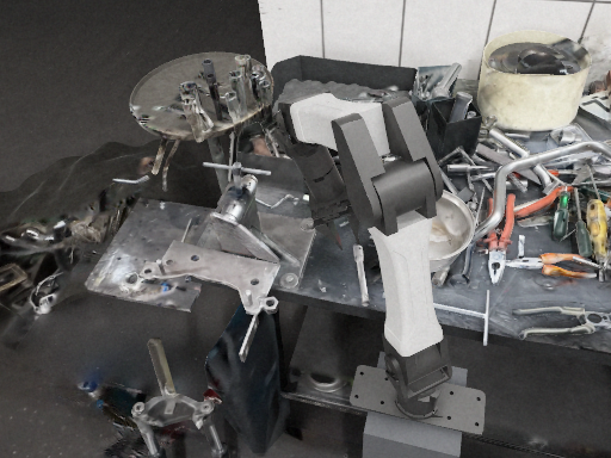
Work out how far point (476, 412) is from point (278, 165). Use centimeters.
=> About 59.2 cm.
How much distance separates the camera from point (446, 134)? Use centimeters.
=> Around 110.2 cm.
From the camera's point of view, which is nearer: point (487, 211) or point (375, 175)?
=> Point (375, 175) is nearer the lens.
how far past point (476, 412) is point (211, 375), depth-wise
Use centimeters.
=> It's 39.2 cm deeper.
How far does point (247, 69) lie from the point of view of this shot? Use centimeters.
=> It's 94.9 cm away.
